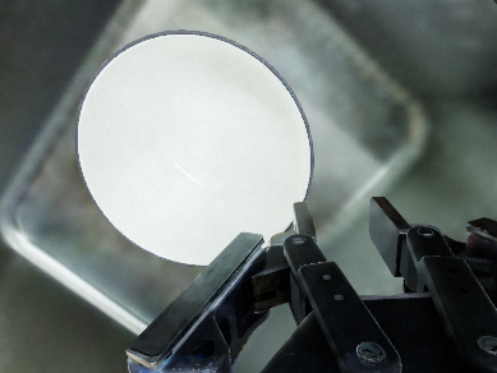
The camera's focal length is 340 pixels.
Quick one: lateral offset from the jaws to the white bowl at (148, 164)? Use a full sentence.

The TCP must translate sideways to align with the white bowl at (148, 164), by 0.13 metres left.

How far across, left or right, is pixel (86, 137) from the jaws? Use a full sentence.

Relative to the jaws, the side-to-side position of pixel (86, 137) is 0.15 metres left.

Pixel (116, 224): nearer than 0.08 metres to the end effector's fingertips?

No.

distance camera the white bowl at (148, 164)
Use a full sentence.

Looking through the camera, the white bowl at (148, 164) is about 0.28 metres away.

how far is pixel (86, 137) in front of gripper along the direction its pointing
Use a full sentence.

Measured along the approach axis, the fingertips are short of pixel (86, 137) by 0.06 metres.

